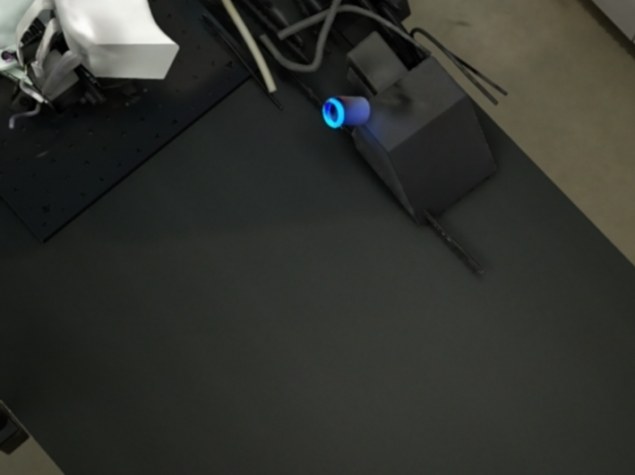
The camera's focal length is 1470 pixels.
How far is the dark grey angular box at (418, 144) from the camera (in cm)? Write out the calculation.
Actual size ≈ 13.4 cm
Edge pixels: (378, 175), (471, 105)
Size in the image = √((471 - 378)² + (175 - 105)²) = 116 px
Depth = focal length × actual size / size in the image = 1470 × 13.4 / 116 = 169.8 cm
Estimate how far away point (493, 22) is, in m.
2.759
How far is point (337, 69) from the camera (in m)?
1.686
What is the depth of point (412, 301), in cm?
160.9
